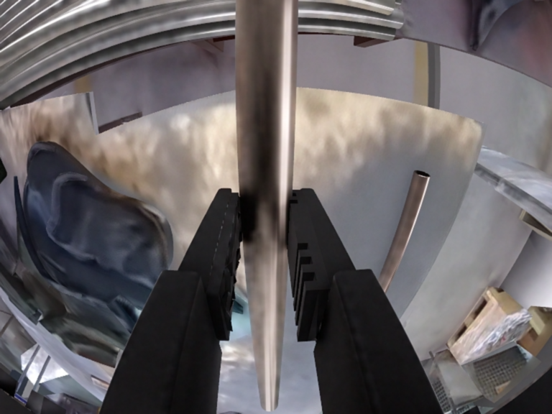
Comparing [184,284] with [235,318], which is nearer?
[184,284]

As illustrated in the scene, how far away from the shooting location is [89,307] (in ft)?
0.71

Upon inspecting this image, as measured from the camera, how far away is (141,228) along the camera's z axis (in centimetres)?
16.7

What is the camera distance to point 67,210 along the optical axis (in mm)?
152

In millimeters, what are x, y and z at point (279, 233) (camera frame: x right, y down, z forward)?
(1, 7, 65)

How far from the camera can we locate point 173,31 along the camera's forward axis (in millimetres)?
117

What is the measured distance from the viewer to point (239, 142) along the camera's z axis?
0.180 ft

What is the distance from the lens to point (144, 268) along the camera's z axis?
181 mm

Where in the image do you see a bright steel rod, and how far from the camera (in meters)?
(62, 27), 0.084 meters

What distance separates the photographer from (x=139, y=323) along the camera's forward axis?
0.02 meters

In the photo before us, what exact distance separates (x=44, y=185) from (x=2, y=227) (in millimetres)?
166

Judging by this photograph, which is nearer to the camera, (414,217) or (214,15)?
(214,15)

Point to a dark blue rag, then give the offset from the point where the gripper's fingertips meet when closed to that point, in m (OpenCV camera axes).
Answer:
[98, 244], offset (-0.141, 0.028, 0.093)

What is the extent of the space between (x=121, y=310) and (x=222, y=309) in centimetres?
22.0

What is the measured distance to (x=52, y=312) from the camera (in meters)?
0.24

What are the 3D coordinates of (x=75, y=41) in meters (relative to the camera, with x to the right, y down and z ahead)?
(-0.137, -0.113, 0.102)

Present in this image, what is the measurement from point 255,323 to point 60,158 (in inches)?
7.61

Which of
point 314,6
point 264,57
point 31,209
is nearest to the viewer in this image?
point 264,57

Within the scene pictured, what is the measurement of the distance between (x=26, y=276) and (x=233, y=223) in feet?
1.26
